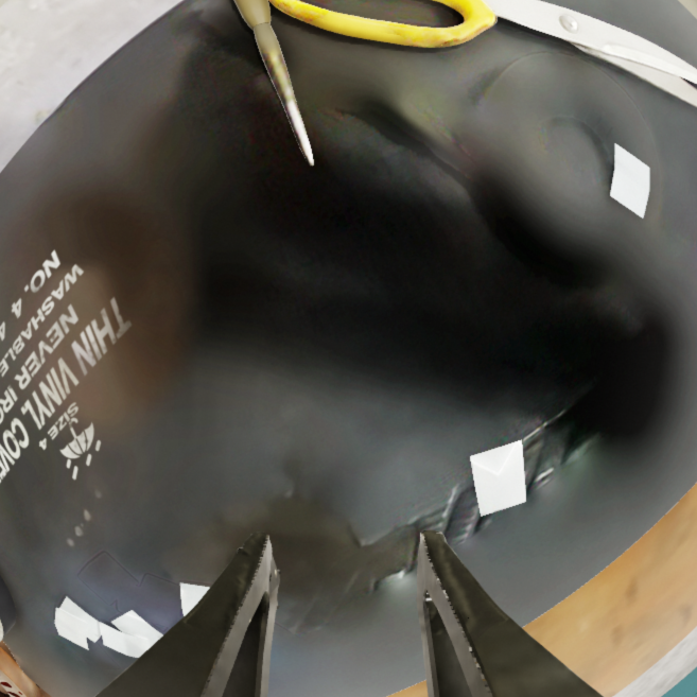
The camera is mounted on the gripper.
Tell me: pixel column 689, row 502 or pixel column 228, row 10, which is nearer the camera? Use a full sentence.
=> When pixel column 689, row 502 and pixel column 228, row 10 are compared by distance to the camera, the closer is pixel column 228, row 10.
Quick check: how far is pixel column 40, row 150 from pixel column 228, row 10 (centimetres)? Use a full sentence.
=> Pixel column 40, row 150 and pixel column 228, row 10 sit about 9.8 centimeters from each other.
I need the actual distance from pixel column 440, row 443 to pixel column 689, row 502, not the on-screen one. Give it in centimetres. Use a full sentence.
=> The Euclidean distance from pixel column 440, row 443 to pixel column 689, row 502 measures 17.6 centimeters.
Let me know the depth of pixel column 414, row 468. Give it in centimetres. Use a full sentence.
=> The distance between the lens and pixel column 414, row 468 is 15.0 centimeters.
